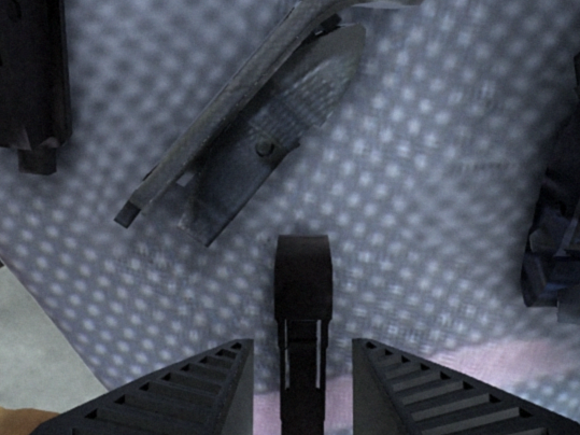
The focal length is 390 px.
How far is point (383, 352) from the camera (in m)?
0.084
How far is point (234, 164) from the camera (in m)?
0.077
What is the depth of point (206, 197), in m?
0.080
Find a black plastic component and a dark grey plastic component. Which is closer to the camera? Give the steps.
Black plastic component: pixel (295, 256), depth ≈ 9.1 cm
Dark grey plastic component: pixel (309, 70), depth ≈ 7.1 cm
Depths: 7.1 < 9.1
Closer to the camera: dark grey plastic component
